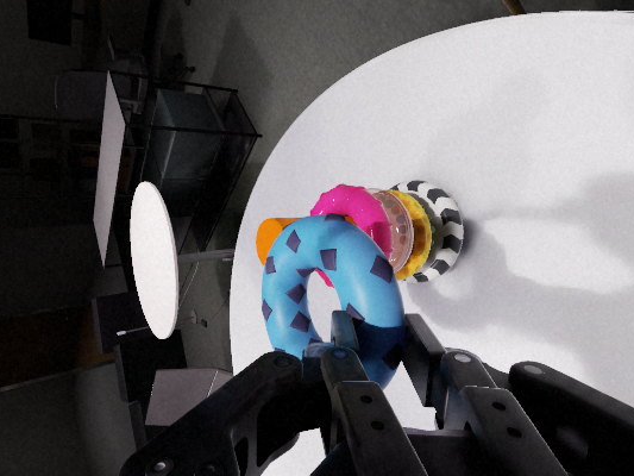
In this image, is the point at (381, 339) over 8cm away from the camera? Write 1 for yes and 0 for no.
1
In this image, is the point at (522, 470) over 5cm away from the camera? Write 1 for yes and 0 for no.
1
In this image, is the point at (338, 242) over 7cm away from the camera? Write 1 for yes and 0 for no.
1
In this image, is the blue ring at (293, 250) over 40cm away from the camera? Write 1 for yes and 0 for no.
0
In this image, is the point at (263, 344) over 32cm away from the camera? Write 1 for yes and 0 for no.
1
In this image, is the point at (287, 364) over 18cm away from the camera? Write 1 for yes and 0 for no.
0
